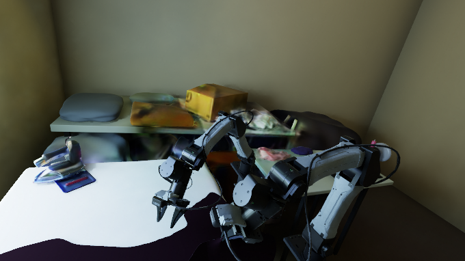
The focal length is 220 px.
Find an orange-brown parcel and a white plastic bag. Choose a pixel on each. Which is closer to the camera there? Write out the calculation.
Orange-brown parcel: pixel (153, 115), depth ≈ 172.8 cm
White plastic bag: pixel (256, 122), depth ≈ 191.4 cm
Compare the depths: 172.8 < 191.4
Closer to the camera: orange-brown parcel
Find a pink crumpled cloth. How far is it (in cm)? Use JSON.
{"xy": [264, 151], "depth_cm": 161.4}
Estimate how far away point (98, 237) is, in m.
0.769
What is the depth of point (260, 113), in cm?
203.6
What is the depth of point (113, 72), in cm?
221.7
